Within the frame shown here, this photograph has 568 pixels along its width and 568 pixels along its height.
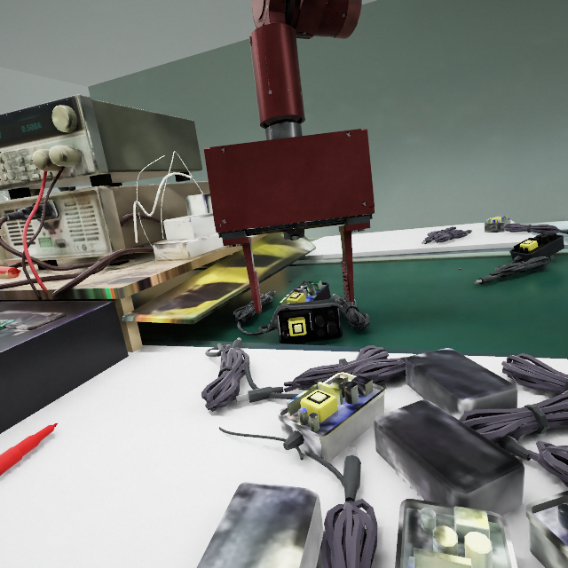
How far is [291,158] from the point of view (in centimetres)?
37.6

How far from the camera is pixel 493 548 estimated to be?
147mm

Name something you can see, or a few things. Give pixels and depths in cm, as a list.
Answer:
- adapter lid (440, 446): 19.6 cm

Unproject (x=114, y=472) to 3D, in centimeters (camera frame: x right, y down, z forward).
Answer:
(-10.8, 12.0, 24.4)

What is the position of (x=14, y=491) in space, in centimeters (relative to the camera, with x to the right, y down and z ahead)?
(-16.8, 12.9, 23.9)

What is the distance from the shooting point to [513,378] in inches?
11.12

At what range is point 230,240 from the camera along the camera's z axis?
1.270 ft

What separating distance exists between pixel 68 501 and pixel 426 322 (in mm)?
362

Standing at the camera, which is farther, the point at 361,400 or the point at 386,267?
the point at 386,267

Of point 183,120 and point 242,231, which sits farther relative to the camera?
point 183,120

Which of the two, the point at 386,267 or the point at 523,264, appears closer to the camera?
the point at 523,264

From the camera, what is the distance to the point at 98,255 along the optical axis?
20.70 inches

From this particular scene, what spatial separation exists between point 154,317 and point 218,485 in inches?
9.45

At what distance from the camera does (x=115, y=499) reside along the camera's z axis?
222mm

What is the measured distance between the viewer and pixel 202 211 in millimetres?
593

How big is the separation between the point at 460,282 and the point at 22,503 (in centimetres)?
54.6

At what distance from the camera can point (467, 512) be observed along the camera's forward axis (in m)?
0.15

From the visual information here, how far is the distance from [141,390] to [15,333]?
4.97 inches
